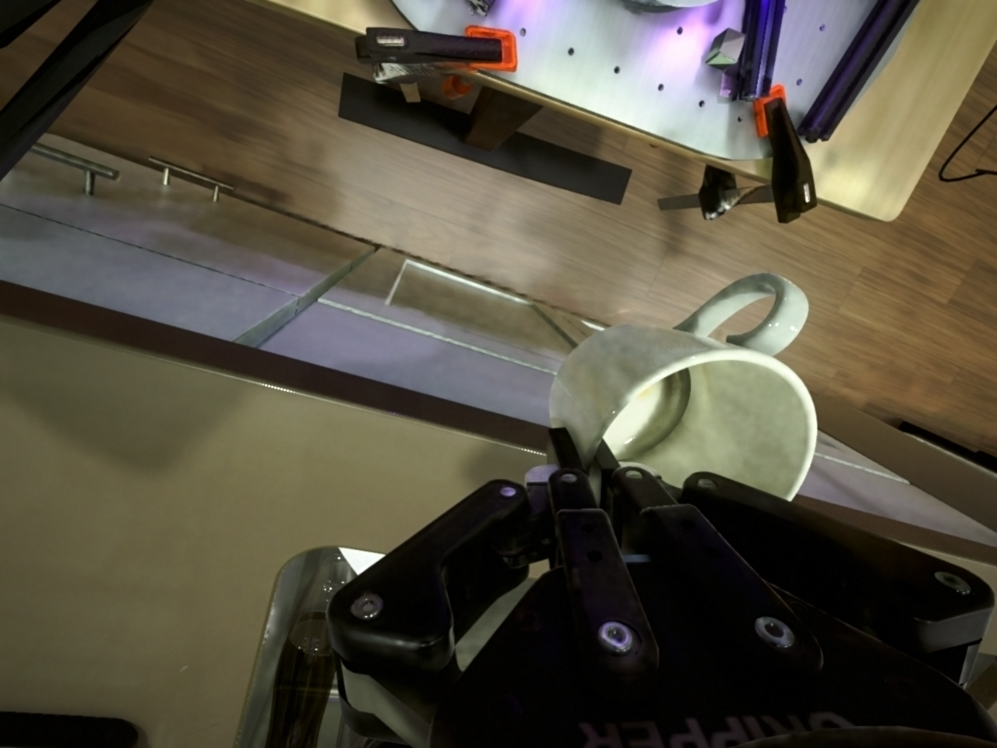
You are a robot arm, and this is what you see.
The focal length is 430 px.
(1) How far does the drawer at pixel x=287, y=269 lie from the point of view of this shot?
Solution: Roughly 47.4 centimetres
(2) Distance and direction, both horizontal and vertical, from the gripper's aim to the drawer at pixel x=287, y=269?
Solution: 25.5 centimetres left, 5.8 centimetres up
